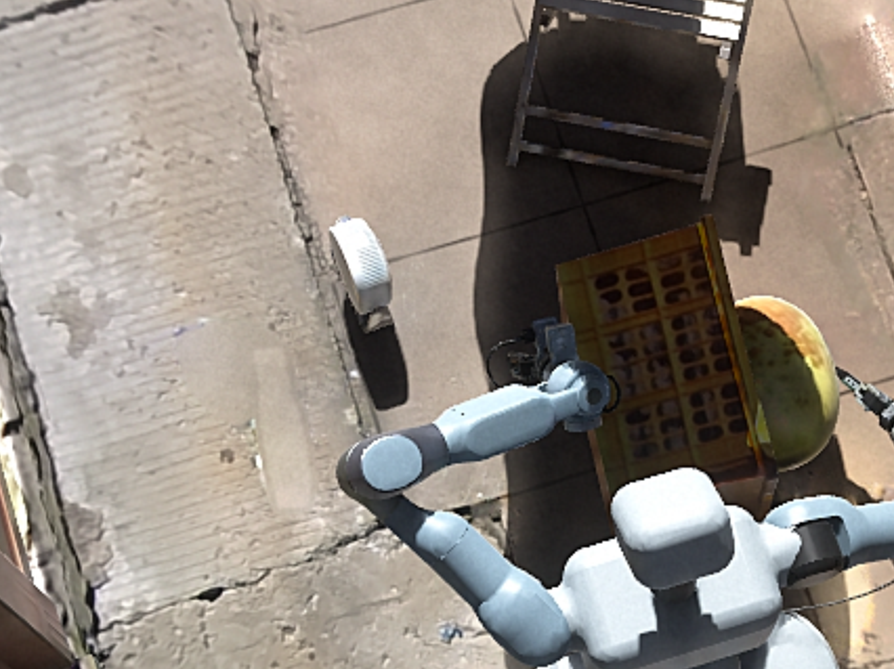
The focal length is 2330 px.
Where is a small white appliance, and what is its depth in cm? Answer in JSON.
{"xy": [366, 250], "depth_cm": 419.2}
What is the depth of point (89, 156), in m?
4.482
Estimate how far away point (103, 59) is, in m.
4.527
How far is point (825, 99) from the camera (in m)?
4.445
